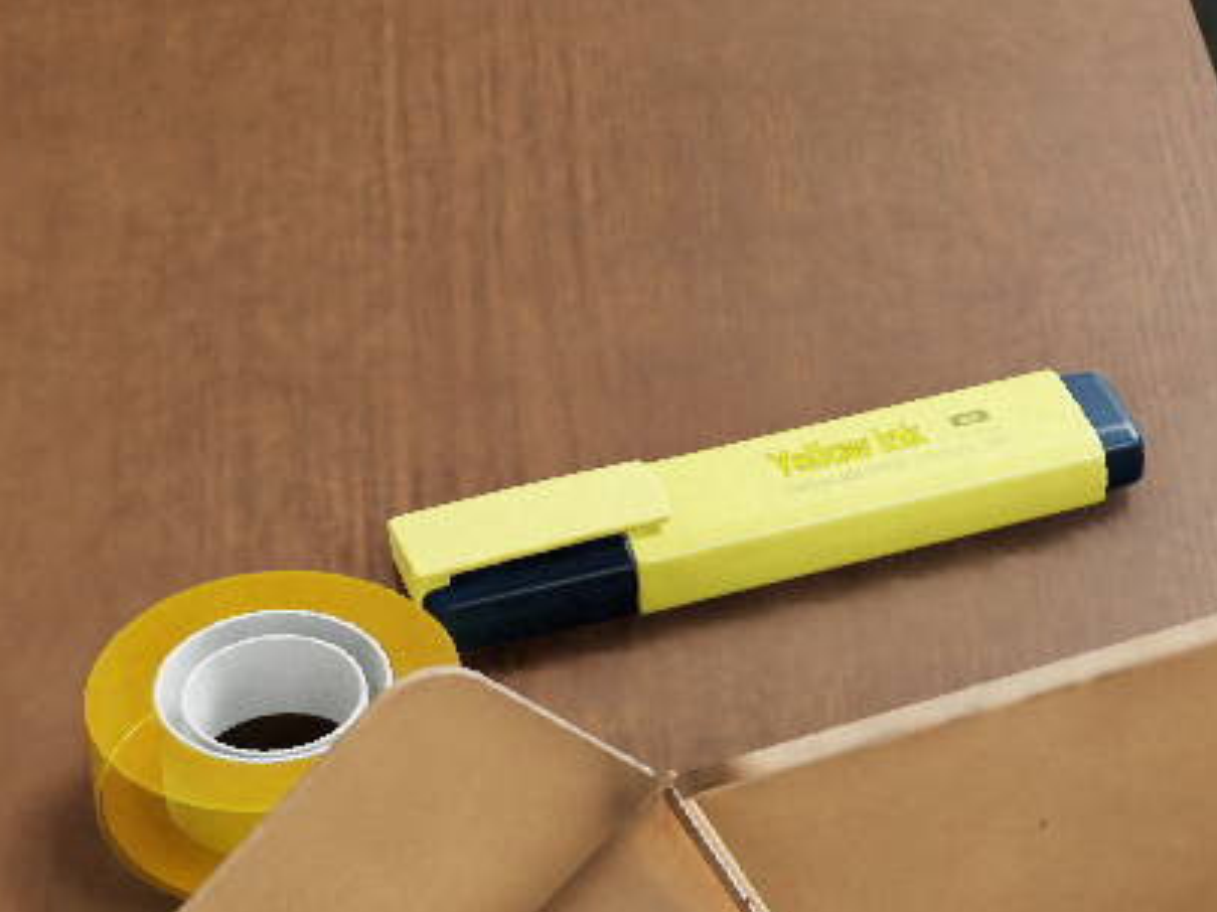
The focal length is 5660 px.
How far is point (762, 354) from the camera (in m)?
0.902
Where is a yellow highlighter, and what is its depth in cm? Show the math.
Pixel: (819, 484)
Endpoints: (628, 543), (1135, 421)
Apparent size = √((1135 - 628)² + (543 - 421)²) = 521 px
Real size ≈ 8.1 cm
Distance = focal length · real size / apparent size = 5660 · 8.1 / 521 = 88.0 cm
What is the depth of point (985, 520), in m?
0.856
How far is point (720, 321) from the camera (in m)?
0.910
